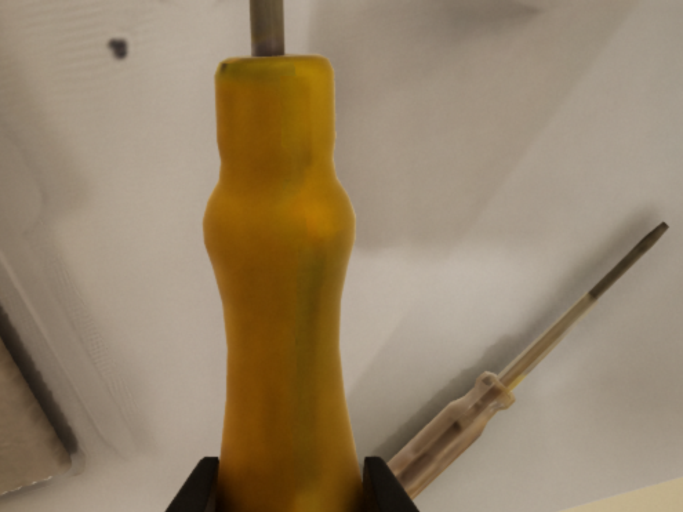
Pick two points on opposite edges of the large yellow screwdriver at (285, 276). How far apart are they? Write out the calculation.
Physical span ≈ 1.9 cm
Opposite edges: (215, 279), (346, 274)
Span in the image = sqrt((346 - 215)^2 + (279 - 274)^2) = 131 px
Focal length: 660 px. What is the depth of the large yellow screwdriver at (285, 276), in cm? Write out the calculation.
Depth = focal length * physical span / span in the image = 660 * 1.9 / 131 = 9.6 cm
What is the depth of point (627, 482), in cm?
19.5
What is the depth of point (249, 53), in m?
0.15
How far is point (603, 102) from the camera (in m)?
0.15
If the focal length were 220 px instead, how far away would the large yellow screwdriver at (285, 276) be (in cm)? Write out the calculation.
Depth = focal length * physical span / span in the image = 220 * 1.9 / 131 = 3.2 cm
